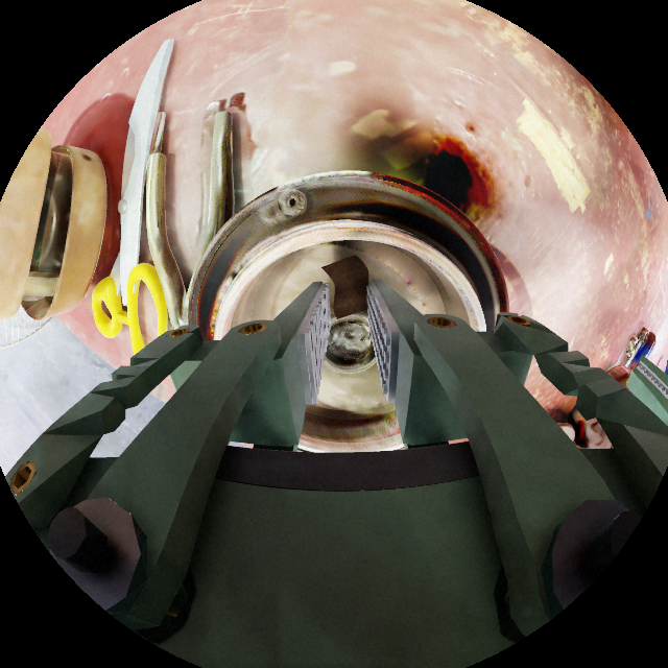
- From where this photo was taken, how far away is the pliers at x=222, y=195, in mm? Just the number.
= 106
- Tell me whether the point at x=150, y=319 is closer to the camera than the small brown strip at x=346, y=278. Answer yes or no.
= No.
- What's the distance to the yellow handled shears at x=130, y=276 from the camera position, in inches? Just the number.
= 5.1
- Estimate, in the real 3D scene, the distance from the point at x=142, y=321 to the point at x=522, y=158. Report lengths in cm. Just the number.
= 30.2
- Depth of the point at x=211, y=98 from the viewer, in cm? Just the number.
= 8.5
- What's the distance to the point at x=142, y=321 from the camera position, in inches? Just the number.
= 6.5
